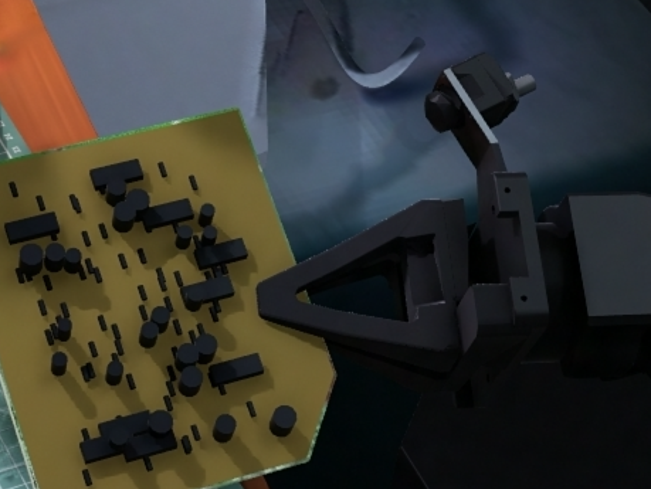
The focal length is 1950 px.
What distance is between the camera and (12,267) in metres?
0.755

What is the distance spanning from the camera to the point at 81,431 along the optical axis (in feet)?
2.401

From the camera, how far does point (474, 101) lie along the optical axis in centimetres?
80.9

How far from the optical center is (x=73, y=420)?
0.734 meters

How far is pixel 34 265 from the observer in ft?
2.448

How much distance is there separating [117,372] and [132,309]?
0.033m

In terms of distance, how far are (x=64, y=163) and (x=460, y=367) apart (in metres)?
0.176

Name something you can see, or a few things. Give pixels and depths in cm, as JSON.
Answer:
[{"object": "circuit board", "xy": [101, 398], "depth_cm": 74.0}]

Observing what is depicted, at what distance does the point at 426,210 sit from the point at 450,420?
2.509 ft

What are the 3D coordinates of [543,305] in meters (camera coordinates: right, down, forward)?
(0.082, 0.023, 0.732)

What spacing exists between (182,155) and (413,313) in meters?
0.114

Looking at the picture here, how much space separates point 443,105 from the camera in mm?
809

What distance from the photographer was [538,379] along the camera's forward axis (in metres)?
1.562

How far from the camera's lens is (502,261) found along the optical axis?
2.522ft

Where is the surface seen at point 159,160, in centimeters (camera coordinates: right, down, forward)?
(-6.6, -3.3, 78.4)
